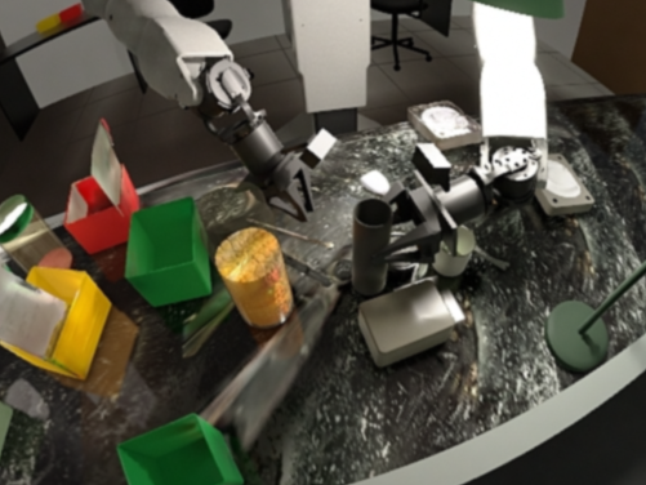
Q: distance from camera to the green bin at <190, 468>?
1: 83.0 cm 2: 56.1 cm 3: 25.7 cm 4: 38.0 cm
A: 4
Q: Measure the tall dark cylinder at <374, 209> to pixel <604, 277>, straight line.
1: 62.4 cm 2: 42.5 cm 3: 91.5 cm
A: 2
Q: Which is farther from the spot the photo was taken from, the grey box at <427, 319> or the red box at <92, 208>?
1: the red box 2: the grey box
A: 1
Q: Estimate the camera's range to the tall dark cylinder at <374, 209>.
1: 93.8 cm 2: 44.6 cm
A: 2
Q: What is the true 3D distance from the grey box at <427, 319> to the red box at <92, 208>?
1: 35.6 cm 2: 65.3 cm
A: 2
Q: Estimate the true distance between pixel <401, 330> and pixel <371, 386>.
1: 3.2 cm 2: 13.2 cm 3: 5.1 cm 4: 8.2 cm
A: 4
Q: Let me know whether pixel <604, 277> is farther from the camera than 70 cm.
1: Yes 2: No
A: 2
